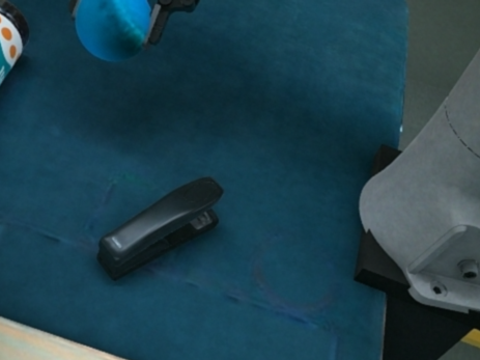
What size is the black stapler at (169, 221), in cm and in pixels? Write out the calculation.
True size ≈ 12.1 cm
Opposite edges: (97, 260), (222, 194)
Size in the image = √((222 − 97)² + (260 − 194)²) = 141 px
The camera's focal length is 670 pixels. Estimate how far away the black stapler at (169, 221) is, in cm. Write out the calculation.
Distance from the camera = focal length × true size / size in the image = 670 × 12.1 / 141 = 57.5 cm
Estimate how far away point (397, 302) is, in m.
0.646
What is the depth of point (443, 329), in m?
0.655
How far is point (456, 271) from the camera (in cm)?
60.0
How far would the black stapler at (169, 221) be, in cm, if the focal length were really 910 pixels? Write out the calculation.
Distance from the camera = focal length × true size / size in the image = 910 × 12.1 / 141 = 78.1 cm
